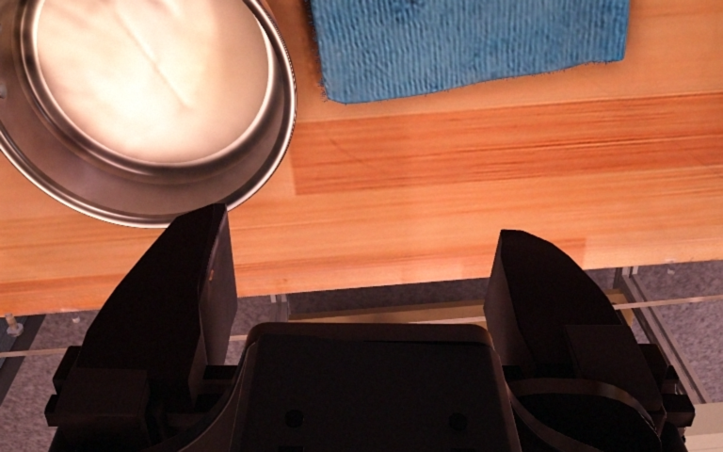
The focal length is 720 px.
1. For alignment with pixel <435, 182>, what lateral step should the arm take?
Best guess: 2.8 centimetres to the right.
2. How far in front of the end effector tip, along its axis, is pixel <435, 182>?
That'd be 11.8 centimetres.
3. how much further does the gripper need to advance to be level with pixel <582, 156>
12.0 centimetres or so.
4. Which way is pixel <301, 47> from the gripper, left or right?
My answer: left.
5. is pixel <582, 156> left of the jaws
no
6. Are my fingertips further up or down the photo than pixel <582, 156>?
The fingertips are further down in the photo.
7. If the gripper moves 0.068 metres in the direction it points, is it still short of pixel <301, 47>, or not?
yes
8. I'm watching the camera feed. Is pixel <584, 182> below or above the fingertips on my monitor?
In the frame, pixel <584, 182> is above the fingertips.
